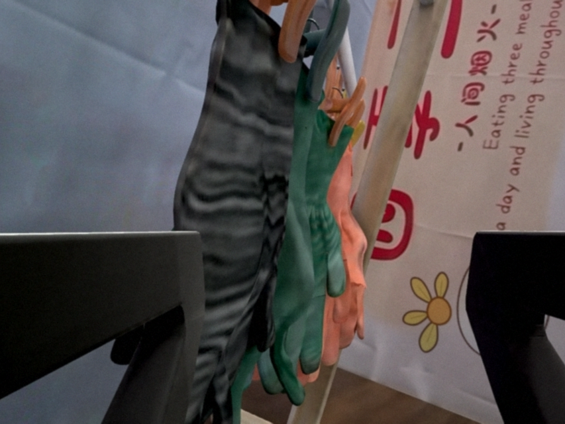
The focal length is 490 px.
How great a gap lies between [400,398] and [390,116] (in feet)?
1.412

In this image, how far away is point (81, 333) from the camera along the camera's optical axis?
39 millimetres

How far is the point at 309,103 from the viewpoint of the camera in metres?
0.235

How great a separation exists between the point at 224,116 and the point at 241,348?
10.1cm

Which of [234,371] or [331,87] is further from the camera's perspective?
[331,87]

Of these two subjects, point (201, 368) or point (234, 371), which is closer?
point (201, 368)

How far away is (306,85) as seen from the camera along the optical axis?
0.736 ft

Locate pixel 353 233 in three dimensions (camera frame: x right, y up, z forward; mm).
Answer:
(64, -19, 445)

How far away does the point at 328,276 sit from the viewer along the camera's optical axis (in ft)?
1.195

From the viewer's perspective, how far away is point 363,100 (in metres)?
0.367

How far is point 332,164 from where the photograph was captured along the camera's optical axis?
340mm

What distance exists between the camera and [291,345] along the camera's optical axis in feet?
1.067

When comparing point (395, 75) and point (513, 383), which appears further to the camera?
point (395, 75)

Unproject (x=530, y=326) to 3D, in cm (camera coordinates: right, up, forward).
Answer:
(3.5, -1.6, 6.8)

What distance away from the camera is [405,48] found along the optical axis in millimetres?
451

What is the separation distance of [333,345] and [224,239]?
0.896ft
